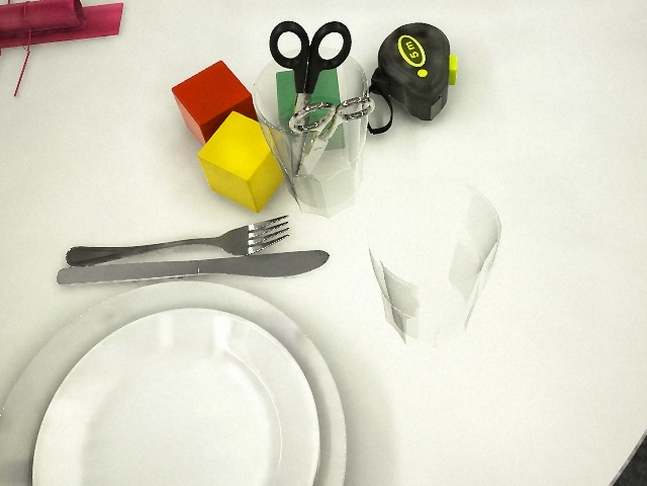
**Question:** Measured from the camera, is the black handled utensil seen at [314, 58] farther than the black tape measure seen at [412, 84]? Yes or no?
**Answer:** no

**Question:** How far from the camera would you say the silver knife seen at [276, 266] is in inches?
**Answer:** Depth: 21.6 inches.

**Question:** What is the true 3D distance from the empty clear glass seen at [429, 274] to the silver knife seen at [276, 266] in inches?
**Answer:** 4.5 inches or so.

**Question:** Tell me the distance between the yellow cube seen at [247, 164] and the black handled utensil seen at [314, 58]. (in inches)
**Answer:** The distance is about 4.0 inches.

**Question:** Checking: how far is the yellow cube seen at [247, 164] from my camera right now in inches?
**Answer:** Its depth is about 21.2 inches.

